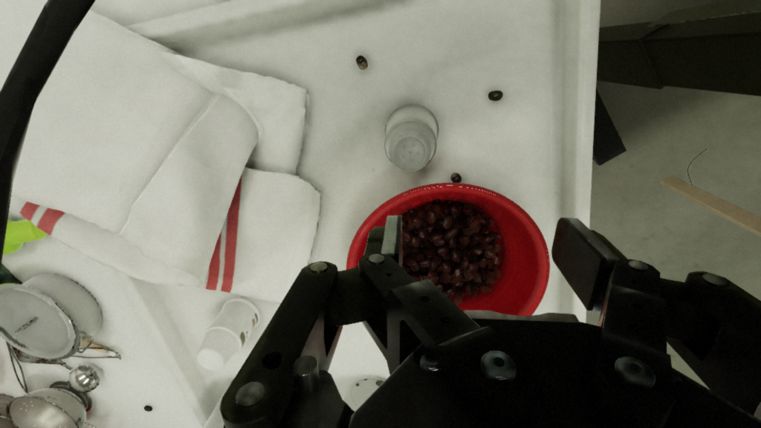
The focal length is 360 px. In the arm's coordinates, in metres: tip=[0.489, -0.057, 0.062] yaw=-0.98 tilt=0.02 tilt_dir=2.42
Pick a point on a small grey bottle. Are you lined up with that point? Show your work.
Small grey bottle: at (416, 147)
Going straight down, the gripper lands at: (449, 150)
Error right in the picture ≈ -0.028 m
Error up in the picture ≈ 0.020 m
Picture right, in the arm's axes = (cos(yaw), sin(yaw)) = (cos(-0.98), sin(-0.98)) = (0.557, -0.830)
Picture up, in the arm's axes = (-sin(yaw), cos(yaw)) = (0.830, 0.557)
Move = error right × picture right + error up × picture up = -0.028 × (0.557, -0.830) + 0.020 × (0.830, 0.557) = (0.001, 0.034) m
Target = tip + move = (0.489, -0.057) + (0.001, 0.034) = (0.490, -0.023) m
Distance to move = √(0.001² + 0.034²) = 0.034 m
Lined up (within 0.02 m)? 0.034 ≥ 0.02, so no
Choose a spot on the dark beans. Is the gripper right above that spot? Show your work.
Dark beans: at (452, 246)
Going straight down, the gripper lands at: (449, 150)
Error right in the picture ≈ 0.006 m
Error up in the picture ≈ -0.082 m
Picture right, in the arm's axes = (cos(yaw), sin(yaw)) = (cos(-0.98), sin(-0.98)) = (0.557, -0.830)
Picture up, in the arm's axes = (-sin(yaw), cos(yaw)) = (0.830, 0.557)
Move = error right × picture right + error up × picture up = 0.006 × (0.557, -0.830) + (-0.082) × (0.830, 0.557) = (-0.065, -0.051) m
Target = tip + move = (0.489, -0.057) + (-0.065, -0.051) = (0.424, -0.108) m
Distance to move = √((-0.065)² + (-0.051)²) = 0.083 m
Lined up (within 0.02 m)? 0.083 ≥ 0.02, so no
